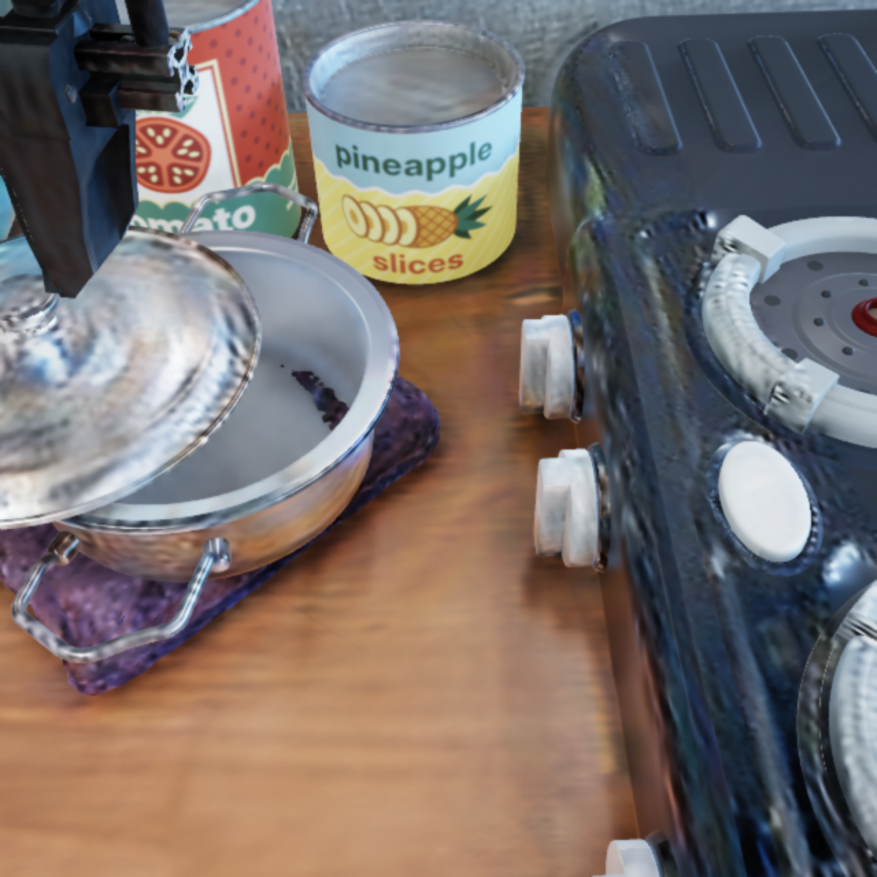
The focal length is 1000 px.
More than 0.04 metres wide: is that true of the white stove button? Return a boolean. False
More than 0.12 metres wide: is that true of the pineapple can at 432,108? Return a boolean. False
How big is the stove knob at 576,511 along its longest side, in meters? 0.028 metres
